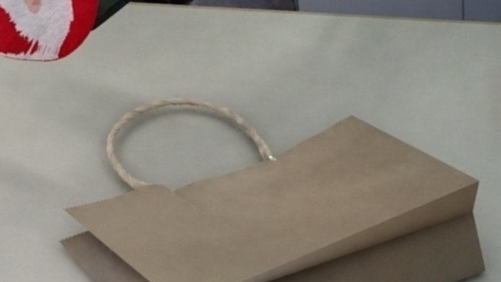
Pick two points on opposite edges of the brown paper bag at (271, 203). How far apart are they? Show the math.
Physical span ≈ 22.1 cm
Opposite edges: (86, 270), (419, 150)
Apparent span = √((419 - 86)² + (270 - 150)²) = 354 px
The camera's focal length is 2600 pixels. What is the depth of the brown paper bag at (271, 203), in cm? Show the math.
Distance from the camera = focal length · physical span / apparent span = 2600 · 22.1 / 354 = 162.3 cm
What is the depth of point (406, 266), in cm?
157.7
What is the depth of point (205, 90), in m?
1.74
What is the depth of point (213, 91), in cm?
174.2
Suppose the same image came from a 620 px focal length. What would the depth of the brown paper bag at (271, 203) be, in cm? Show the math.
Distance from the camera = focal length · physical span / apparent span = 620 · 22.1 / 354 = 38.7 cm
